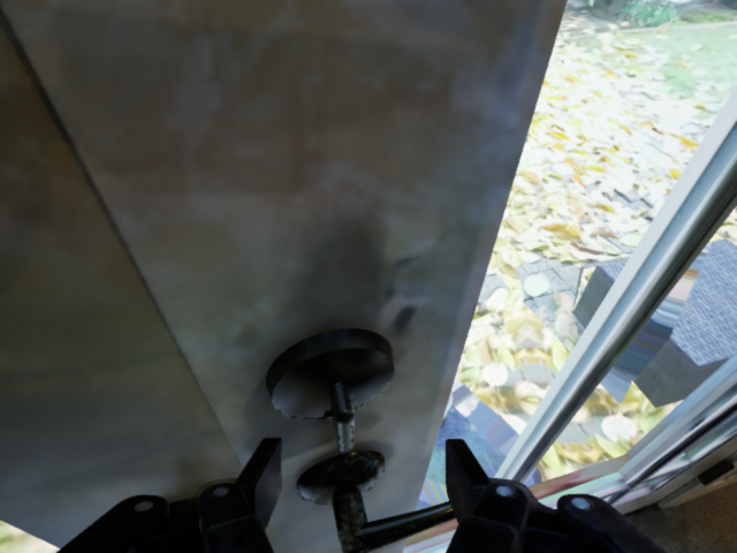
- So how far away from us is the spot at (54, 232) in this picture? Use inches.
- 4.7in
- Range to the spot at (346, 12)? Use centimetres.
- 10.2cm
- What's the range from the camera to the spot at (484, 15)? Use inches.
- 4.4in
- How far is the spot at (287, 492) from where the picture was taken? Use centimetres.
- 30.4cm
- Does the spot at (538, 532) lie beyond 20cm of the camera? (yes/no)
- No
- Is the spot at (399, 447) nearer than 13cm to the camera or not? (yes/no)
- No
